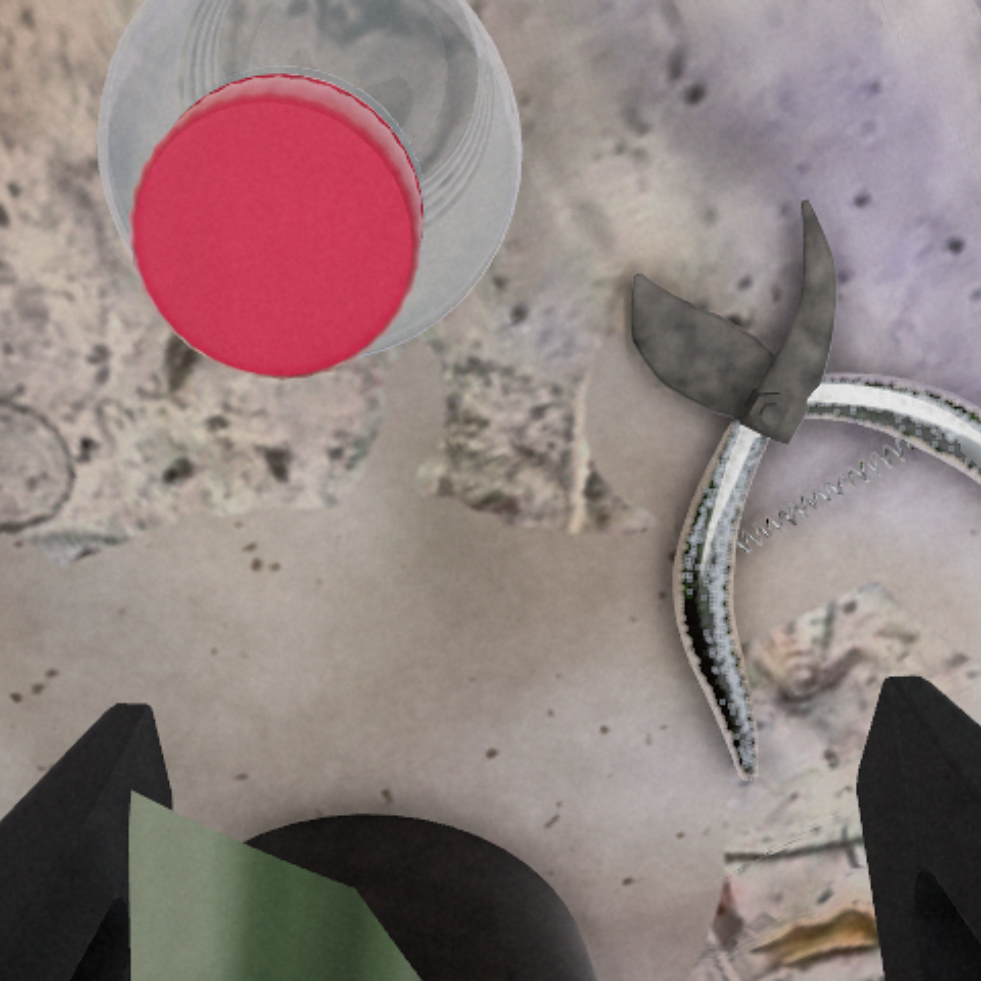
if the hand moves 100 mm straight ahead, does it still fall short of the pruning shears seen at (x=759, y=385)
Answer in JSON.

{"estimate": true}

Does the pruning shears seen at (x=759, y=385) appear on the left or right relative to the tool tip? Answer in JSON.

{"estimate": "right"}

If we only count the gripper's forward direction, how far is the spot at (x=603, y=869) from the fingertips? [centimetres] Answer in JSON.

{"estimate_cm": 18.0}

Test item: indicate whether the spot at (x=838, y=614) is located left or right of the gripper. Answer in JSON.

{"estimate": "right"}

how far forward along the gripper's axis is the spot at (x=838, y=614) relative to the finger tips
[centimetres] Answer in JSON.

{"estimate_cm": 20.8}

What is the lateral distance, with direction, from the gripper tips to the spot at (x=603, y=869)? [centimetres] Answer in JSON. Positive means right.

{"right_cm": 3.8}

